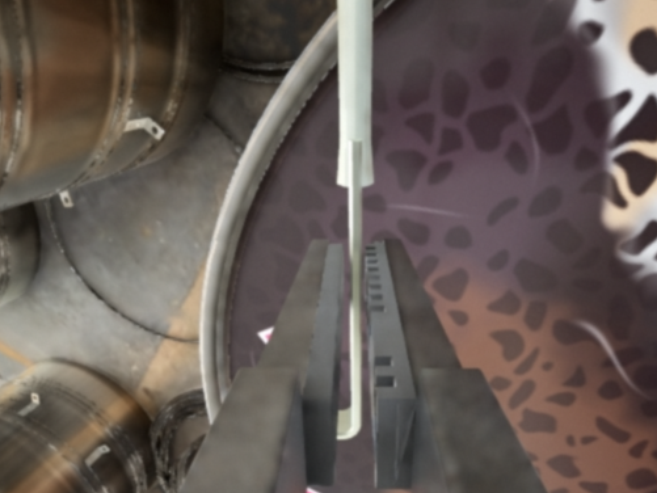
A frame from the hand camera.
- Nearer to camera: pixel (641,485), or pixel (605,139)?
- Closer: pixel (605,139)
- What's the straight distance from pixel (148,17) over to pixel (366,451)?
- Around 0.464 meters, point to point.
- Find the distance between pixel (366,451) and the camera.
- Looks like 0.197 meters.
